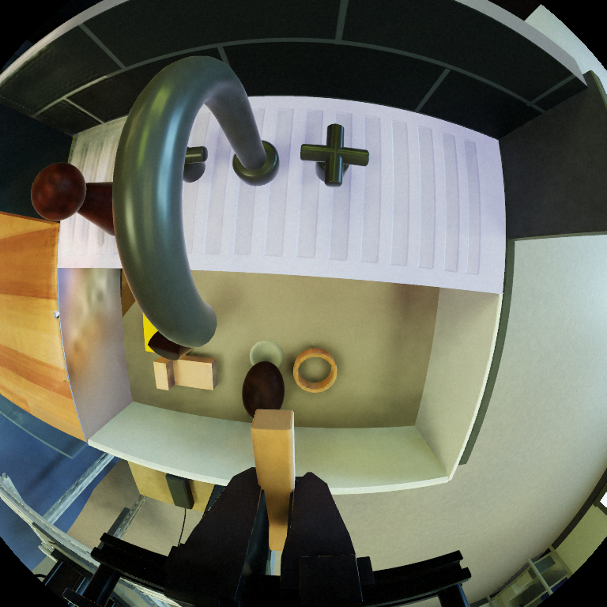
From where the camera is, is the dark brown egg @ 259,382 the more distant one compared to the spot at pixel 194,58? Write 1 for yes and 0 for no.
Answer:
1
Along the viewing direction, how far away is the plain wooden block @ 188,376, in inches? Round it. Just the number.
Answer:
9
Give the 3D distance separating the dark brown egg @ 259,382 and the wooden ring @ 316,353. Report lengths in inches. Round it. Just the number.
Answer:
2
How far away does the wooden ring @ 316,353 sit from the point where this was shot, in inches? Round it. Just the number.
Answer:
9
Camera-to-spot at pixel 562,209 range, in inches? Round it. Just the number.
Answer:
3
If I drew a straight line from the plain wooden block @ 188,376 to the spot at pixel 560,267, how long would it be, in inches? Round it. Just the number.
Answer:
48
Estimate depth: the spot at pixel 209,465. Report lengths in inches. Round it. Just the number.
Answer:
7
